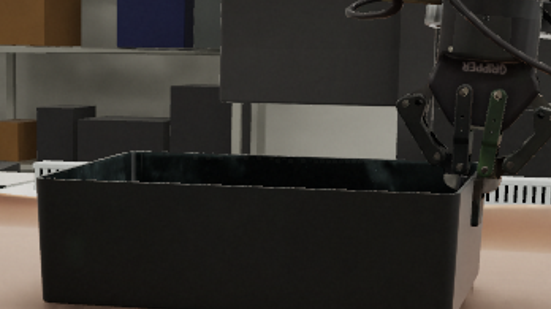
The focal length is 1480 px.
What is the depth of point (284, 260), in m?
1.074
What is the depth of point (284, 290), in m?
1.079
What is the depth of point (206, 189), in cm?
107.7
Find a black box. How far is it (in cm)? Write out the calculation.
Position in the image: (369, 228)
Edge pixels: (38, 228), (481, 245)
Apparent size = √((481 - 38)² + (245 - 228)²) = 443 px
Real size ≈ 33.9 cm
Depth = focal length · real size / apparent size = 1480 · 33.9 / 443 = 113.3 cm
